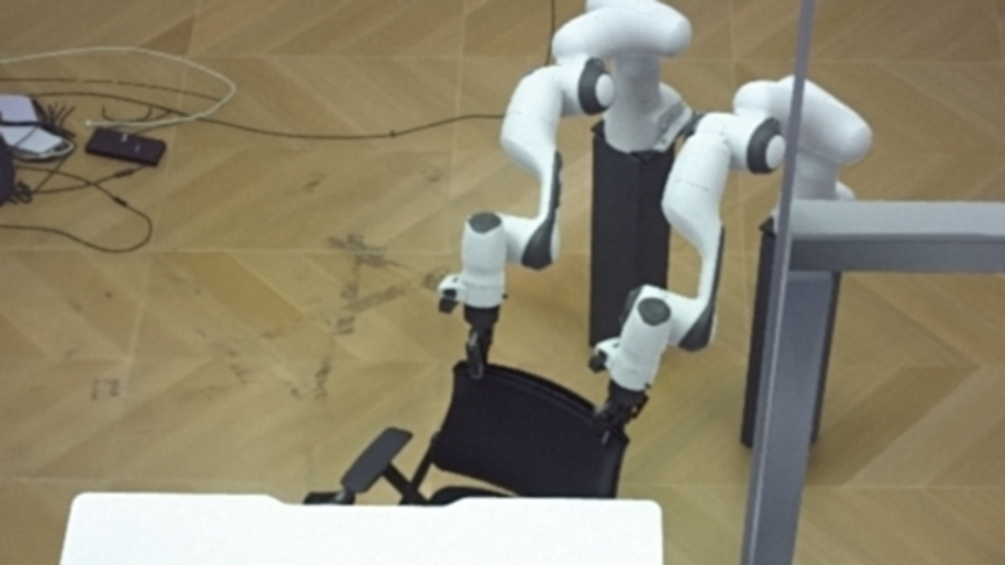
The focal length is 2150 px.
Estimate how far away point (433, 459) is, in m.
4.610
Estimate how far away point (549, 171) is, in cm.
442.6
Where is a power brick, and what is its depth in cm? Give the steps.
Pixel: (149, 156)
Endpoints: (88, 139), (163, 154)
Size in pixels = √((163 - 88)² + (154 - 139)²) = 76 px
Physical size ≈ 22.3 cm
Depth = focal length · physical size / size in pixels = 2150 · 22.3 / 76 = 630.9 cm
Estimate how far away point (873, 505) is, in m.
5.297
